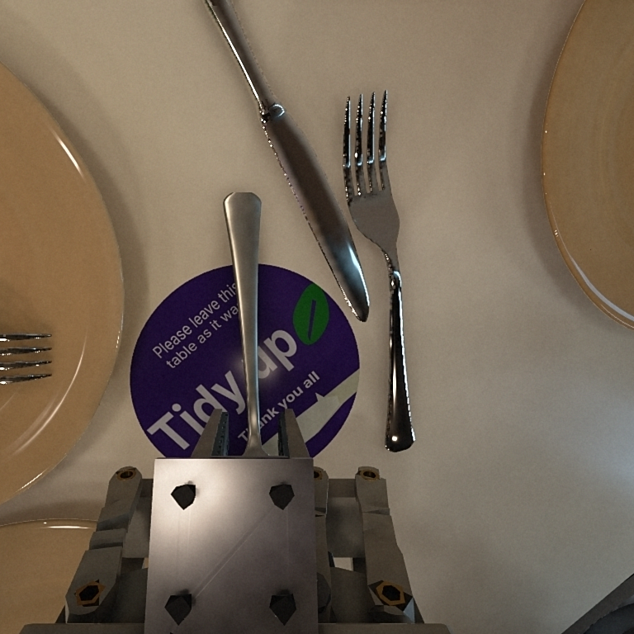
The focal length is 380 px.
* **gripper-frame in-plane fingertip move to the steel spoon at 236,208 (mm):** left by 8, up by 107
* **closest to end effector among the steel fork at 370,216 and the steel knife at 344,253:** steel knife
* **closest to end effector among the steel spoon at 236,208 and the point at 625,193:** steel spoon at 236,208
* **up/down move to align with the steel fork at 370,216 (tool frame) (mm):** up by 103
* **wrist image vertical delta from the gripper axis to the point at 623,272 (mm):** up by 74
